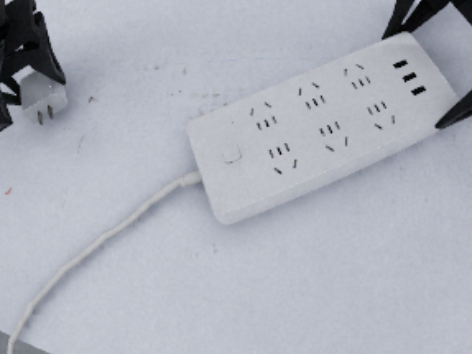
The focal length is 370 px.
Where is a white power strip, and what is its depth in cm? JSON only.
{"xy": [384, 99], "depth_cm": 25.9}
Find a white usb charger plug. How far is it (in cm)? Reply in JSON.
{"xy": [33, 97], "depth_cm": 35.7}
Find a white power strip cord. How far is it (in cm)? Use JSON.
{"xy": [68, 267], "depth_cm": 29.3}
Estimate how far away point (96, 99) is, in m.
0.380
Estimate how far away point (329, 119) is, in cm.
26.7
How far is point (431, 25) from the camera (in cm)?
30.1
